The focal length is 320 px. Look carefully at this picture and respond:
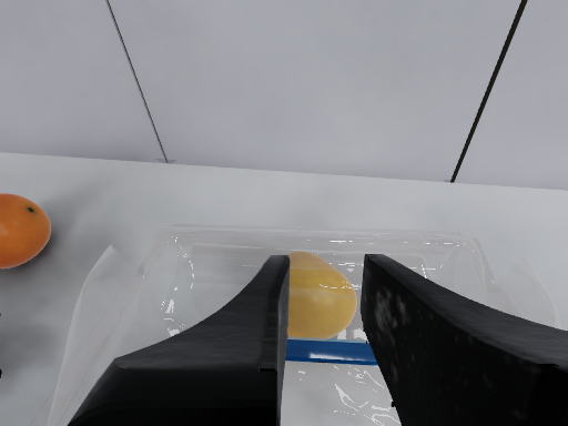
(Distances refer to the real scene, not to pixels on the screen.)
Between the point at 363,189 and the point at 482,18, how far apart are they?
204 millimetres

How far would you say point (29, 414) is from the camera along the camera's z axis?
0.252 meters

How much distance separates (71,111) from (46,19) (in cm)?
11.8

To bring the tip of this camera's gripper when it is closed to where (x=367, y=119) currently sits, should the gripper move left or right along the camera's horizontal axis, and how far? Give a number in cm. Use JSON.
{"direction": "right", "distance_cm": 8.4}

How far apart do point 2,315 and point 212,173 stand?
272 millimetres

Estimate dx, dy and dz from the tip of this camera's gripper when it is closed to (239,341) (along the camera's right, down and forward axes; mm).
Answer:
(-20, -3, -59)

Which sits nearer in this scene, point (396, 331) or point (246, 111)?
point (396, 331)

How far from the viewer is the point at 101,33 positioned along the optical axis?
36.8 centimetres

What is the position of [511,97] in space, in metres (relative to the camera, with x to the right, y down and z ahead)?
(0.233, -0.119, 0.328)

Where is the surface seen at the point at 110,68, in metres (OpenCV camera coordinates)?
(-0.214, -0.179, 0.396)

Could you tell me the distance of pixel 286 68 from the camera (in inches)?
13.81

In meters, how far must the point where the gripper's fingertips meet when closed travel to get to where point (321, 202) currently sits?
0.296

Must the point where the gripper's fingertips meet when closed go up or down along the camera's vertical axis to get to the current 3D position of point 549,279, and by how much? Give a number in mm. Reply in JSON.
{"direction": "down", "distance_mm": 41}

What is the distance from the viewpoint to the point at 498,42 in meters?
0.297

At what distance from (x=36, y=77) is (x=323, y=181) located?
40.3 centimetres

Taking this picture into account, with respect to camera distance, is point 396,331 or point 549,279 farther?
point 549,279

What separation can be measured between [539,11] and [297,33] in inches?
8.35

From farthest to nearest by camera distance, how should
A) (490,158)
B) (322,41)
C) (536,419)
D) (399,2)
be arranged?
(490,158)
(322,41)
(399,2)
(536,419)

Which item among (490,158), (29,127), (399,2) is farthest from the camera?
(29,127)

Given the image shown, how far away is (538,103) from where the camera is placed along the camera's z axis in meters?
0.328

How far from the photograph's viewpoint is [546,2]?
10.66 inches

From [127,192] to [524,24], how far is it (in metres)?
0.473

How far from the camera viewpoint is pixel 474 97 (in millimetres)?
335

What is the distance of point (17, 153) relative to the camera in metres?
0.521

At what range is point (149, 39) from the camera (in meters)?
0.362

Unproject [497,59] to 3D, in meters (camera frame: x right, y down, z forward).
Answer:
(0.204, -0.147, 0.307)

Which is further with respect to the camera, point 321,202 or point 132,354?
point 321,202
